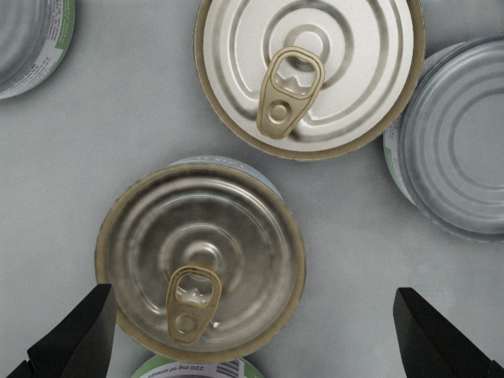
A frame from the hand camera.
vertical gripper-frame offset to the point at (422, 25) (inches)? No need to be exact.
Answer: up: 2
The point at (243, 196) is how far from the camera (inches)? No need to be exact.
Answer: 8
How far is it, along the gripper's heading, from the fingertips to the point at (422, 25) (inches)? No need to be exact.
Answer: 3
